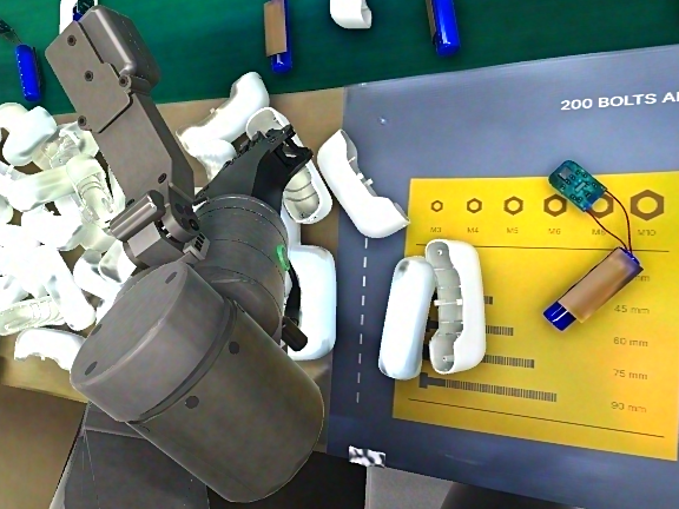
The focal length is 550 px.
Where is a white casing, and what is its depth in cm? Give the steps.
Pixel: (410, 296)
Edge pixels: (397, 378), (418, 255)
Apparent size = √((418 - 397)² + (378 - 255)²) = 125 px
Real size ≈ 9.3 cm
Distance = focal length × real size / apparent size = 550 × 9.3 / 125 = 40.9 cm
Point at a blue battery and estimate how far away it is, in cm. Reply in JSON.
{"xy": [569, 304], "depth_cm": 37.2}
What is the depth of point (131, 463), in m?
0.229
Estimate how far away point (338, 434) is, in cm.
45.8
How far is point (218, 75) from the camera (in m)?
0.547
